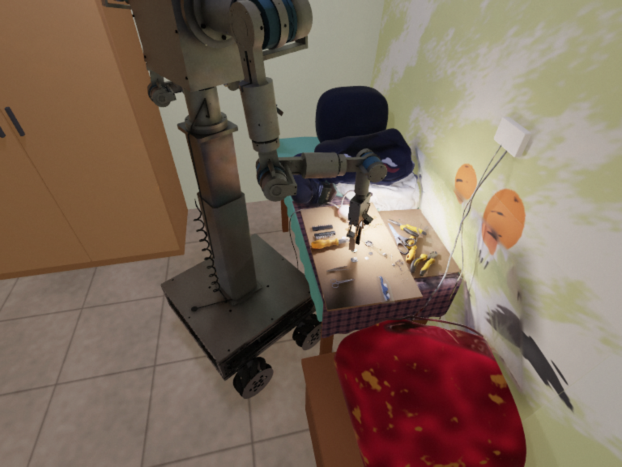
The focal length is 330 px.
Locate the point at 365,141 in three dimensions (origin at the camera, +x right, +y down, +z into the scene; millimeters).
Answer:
(272, -457, 1655)

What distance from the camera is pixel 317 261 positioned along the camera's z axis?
1255mm

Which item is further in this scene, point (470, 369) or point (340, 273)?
point (340, 273)

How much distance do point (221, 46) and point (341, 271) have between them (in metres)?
0.793

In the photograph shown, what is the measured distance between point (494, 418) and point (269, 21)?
1.090m

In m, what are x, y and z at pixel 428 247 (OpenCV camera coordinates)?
(0.472, 0.057, 1.344)

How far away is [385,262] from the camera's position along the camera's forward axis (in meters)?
1.258

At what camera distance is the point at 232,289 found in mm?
1533

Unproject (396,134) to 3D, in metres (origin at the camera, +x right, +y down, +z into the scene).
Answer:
(0.425, -0.490, 1.657)

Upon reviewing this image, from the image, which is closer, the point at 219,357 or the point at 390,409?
the point at 390,409

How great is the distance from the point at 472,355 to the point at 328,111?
130.0 centimetres

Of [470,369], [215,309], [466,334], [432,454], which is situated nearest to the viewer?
[432,454]

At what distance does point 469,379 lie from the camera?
0.949m

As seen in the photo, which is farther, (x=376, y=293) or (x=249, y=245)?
(x=249, y=245)

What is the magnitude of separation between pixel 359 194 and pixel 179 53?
0.633 m

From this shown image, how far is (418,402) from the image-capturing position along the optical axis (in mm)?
920

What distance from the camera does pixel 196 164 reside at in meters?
1.170

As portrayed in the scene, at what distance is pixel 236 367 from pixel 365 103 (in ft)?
4.715

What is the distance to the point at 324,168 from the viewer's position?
91.8cm

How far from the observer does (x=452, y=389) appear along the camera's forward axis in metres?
0.932

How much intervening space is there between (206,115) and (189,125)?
0.064 m

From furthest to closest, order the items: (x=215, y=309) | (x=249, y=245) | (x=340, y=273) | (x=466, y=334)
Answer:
(x=215, y=309) → (x=249, y=245) → (x=340, y=273) → (x=466, y=334)

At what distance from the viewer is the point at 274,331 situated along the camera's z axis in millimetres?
1636
